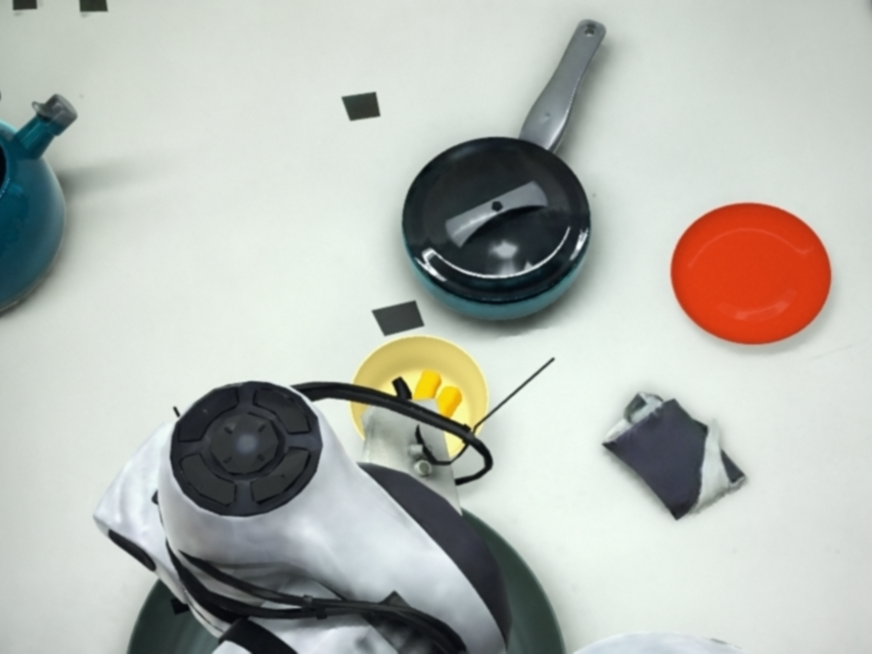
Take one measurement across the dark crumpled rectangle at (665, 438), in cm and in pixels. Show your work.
Real size ≈ 7.6 cm
Edges: (630, 402), (719, 493)
Size in pixels = sqrt((719 - 630)^2 + (493 - 402)^2) = 127 px
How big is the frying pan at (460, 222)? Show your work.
Real size ≈ 11.3 cm
Edges: (402, 218), (590, 218)
Size in pixels = 590 - 402 = 188 px
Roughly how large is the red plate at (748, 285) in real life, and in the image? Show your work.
Real size ≈ 9.7 cm
Edges: (670, 273), (831, 273)
Size in pixels = 831 - 670 = 161 px
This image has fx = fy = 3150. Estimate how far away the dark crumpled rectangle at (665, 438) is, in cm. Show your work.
Distance from the camera = focal length * real size / size in pixels = 3150 * 7.6 / 127 = 188.5 cm
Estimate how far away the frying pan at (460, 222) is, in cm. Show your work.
Distance from the camera = focal length * real size / size in pixels = 3150 * 11.3 / 188 = 189.3 cm
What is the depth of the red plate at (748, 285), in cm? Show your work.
Distance from the camera = focal length * real size / size in pixels = 3150 * 9.7 / 161 = 189.8 cm
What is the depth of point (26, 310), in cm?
190.1
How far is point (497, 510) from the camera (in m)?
1.851
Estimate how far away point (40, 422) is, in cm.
187.1
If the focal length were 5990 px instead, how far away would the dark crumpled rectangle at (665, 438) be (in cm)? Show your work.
Distance from the camera = focal length * real size / size in pixels = 5990 * 7.6 / 127 = 358.5 cm
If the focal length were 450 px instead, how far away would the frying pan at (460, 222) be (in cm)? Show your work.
Distance from the camera = focal length * real size / size in pixels = 450 * 11.3 / 188 = 27.0 cm
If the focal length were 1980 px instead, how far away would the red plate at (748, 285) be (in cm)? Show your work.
Distance from the camera = focal length * real size / size in pixels = 1980 * 9.7 / 161 = 119.3 cm
